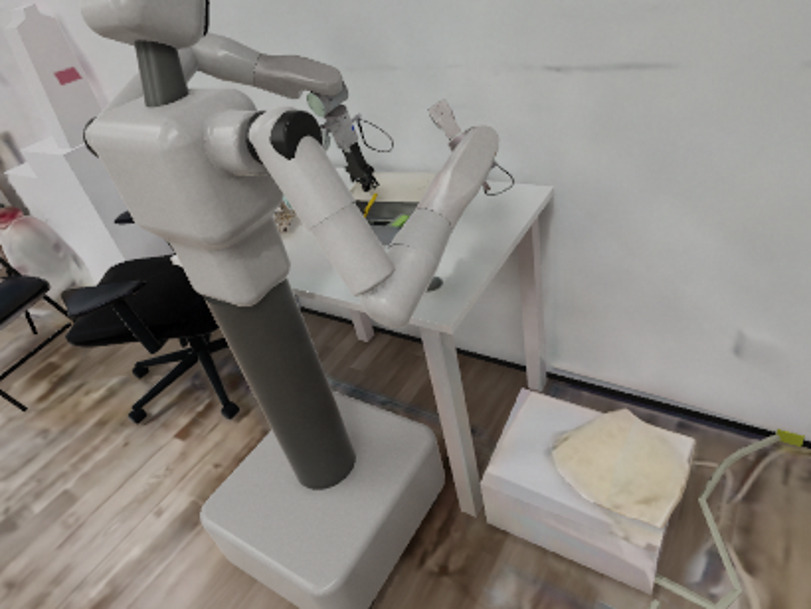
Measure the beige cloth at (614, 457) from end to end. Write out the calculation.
True size ~ 31.1 cm
Opposite edges: (564, 435), (684, 489)
Apparent size = sqrt((684 - 564)**2 + (489 - 435)**2) = 132 px
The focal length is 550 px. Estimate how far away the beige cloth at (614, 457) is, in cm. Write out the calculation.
Depth = focal length * true size / apparent size = 550 * 31.1 / 132 = 129.6 cm
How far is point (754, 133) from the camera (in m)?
1.17
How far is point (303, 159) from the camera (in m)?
0.81
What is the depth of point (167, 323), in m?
1.88
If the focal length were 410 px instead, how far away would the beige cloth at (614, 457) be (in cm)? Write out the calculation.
Depth = focal length * true size / apparent size = 410 * 31.1 / 132 = 96.6 cm
